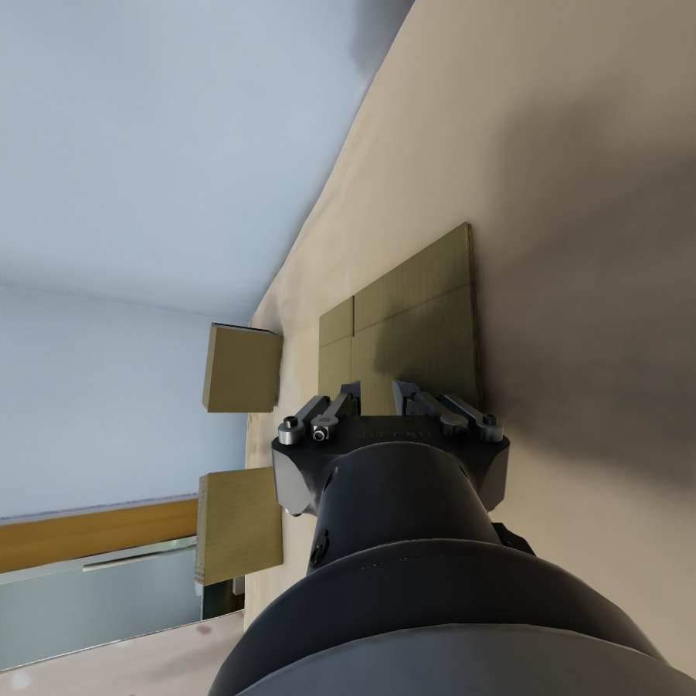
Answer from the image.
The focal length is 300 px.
Input: Can you see whether the spot at <354, 607> or the spot at <443, 388> is farther from the camera?
Output: the spot at <443, 388>
Input: From where this photo was taken, how far away is the spot at <449, 398>?
Output: 0.143 m
Input: I'm trying to figure out how much farther back the spot at <248, 500> is than the spot at <346, 307>. Any idea?
Output: 0.108 m
Input: Tell me the distance between the camera and the spot at <249, 526>.
Output: 0.406 m
Input: How much is the distance from the spot at <248, 500> to the spot at <433, 271>?
Output: 0.392 m
Input: Camera distance of the spot at <433, 271>?
Output: 0.207 m
Input: I want to know how far the spot at <249, 526> is from the spot at <449, 398>.
Output: 0.387 m
Input: So how far is the spot at <443, 388> from the spot at <346, 307>?
Output: 0.155 m
